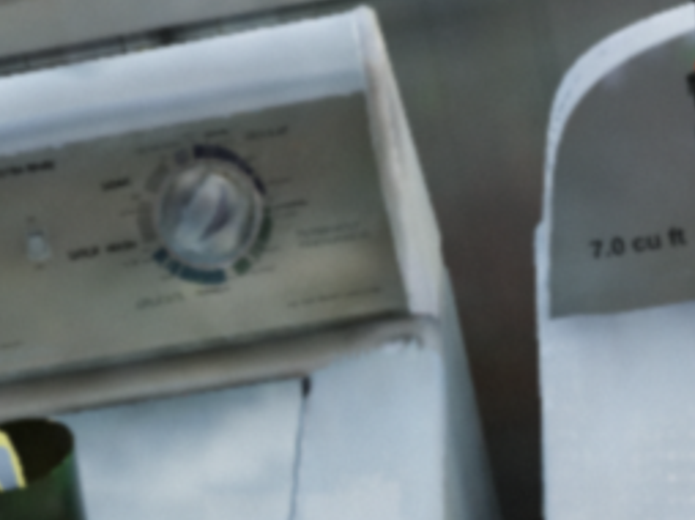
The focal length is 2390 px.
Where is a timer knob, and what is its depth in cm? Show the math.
Location: (212, 214)
Edge pixels: (172, 248), (240, 180)
Apparent size = sqrt((240 - 172)**2 + (248 - 180)**2) = 96 px
True size ~ 6.5 cm
Distance from the camera = focal length * true size / apparent size = 2390 * 6.5 / 96 = 161.8 cm
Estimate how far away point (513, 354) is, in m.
1.989
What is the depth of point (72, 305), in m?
1.631
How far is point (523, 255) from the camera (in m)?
1.940
